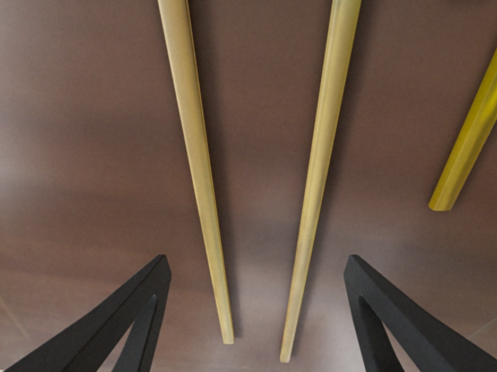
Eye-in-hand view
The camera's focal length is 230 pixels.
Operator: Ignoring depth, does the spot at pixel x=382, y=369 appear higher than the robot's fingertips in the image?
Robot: No
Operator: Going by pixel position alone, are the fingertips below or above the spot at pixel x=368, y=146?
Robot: Below
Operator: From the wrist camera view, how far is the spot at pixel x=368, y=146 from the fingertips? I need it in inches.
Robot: 2.6 in
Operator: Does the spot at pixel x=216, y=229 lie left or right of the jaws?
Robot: Left
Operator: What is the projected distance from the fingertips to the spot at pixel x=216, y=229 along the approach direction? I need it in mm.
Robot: 15 mm
